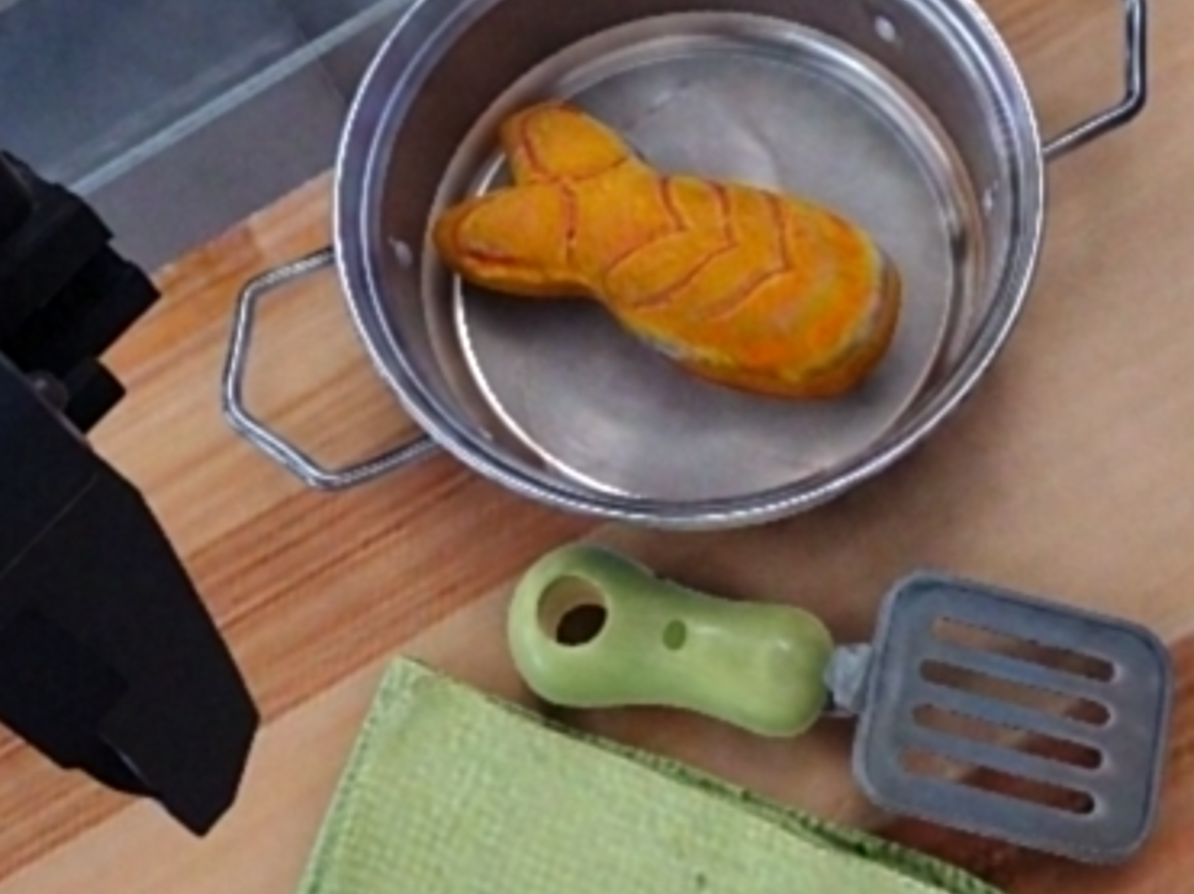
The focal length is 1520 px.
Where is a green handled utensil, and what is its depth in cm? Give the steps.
Location: (757, 657)
Edges: (515, 589), (1165, 755)
Span in the image = √((1165 - 515)² + (755 - 589)²) = 671 px
True span ≈ 9.3 cm
Distance = focal length · true span / span in the image = 1520 · 9.3 / 671 = 21.1 cm
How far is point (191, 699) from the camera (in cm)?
11.9
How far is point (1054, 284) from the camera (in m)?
0.24
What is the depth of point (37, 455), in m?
0.10
